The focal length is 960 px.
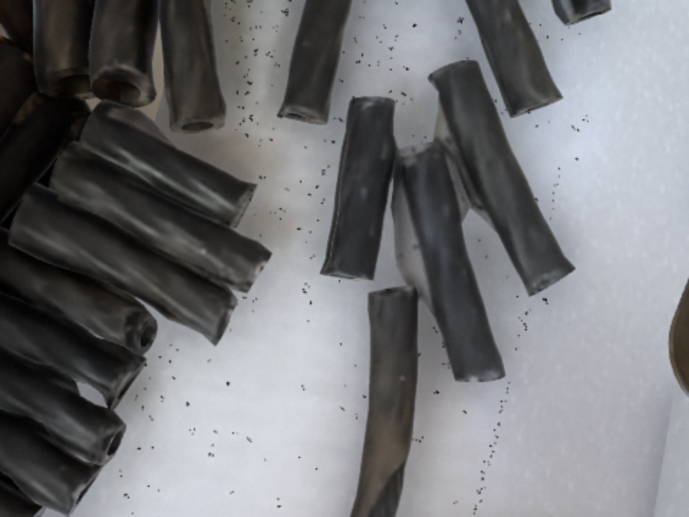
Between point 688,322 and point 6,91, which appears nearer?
point 688,322

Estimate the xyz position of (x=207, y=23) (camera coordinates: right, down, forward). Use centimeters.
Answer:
(-3.2, -5.4, 22.0)

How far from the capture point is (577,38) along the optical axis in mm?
243

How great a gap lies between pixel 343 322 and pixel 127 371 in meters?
0.051

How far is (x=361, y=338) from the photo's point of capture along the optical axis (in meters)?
0.225

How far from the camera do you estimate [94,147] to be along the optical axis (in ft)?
0.699

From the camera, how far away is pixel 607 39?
24.5 cm

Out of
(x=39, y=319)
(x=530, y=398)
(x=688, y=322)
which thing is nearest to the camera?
(x=688, y=322)

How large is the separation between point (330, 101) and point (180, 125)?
35 mm

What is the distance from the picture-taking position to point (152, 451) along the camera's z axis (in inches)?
8.46

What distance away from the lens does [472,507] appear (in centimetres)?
22.3

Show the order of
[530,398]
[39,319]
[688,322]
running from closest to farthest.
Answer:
[688,322] < [39,319] < [530,398]

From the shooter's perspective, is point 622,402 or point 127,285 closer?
point 127,285

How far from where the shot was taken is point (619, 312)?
235 mm

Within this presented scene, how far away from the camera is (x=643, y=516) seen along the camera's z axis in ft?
0.751

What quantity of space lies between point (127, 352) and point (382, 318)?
0.057 m

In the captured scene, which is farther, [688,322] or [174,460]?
[174,460]

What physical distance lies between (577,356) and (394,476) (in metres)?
0.055

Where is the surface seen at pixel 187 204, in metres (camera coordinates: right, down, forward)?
(-0.035, -0.012, 0.215)

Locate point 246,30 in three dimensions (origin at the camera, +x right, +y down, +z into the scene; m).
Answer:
(-0.024, -0.055, 0.231)

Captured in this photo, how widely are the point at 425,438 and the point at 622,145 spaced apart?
0.288ft

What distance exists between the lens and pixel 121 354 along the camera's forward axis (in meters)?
0.207

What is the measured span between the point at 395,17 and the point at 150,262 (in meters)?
0.086
